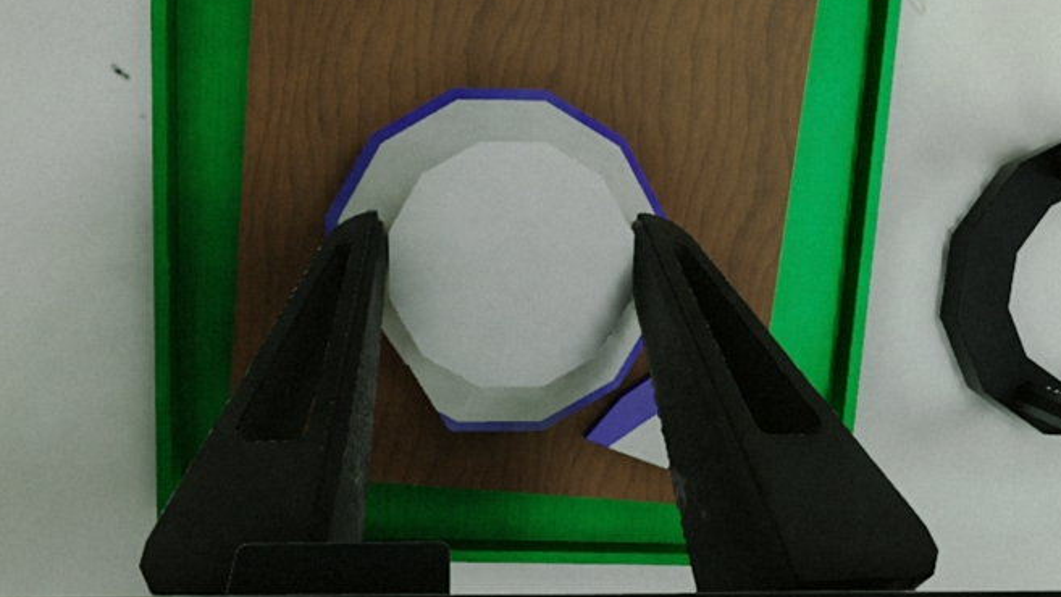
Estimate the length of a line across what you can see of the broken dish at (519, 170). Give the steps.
Real span: about 7.7 cm
Edge pixels: (426, 103), (598, 396)
Span in the image = sqrt((598 - 426)^2 + (396 - 103)^2) = 340 px
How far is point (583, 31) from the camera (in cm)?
17.4
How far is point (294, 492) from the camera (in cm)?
7.1
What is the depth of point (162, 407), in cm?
17.7
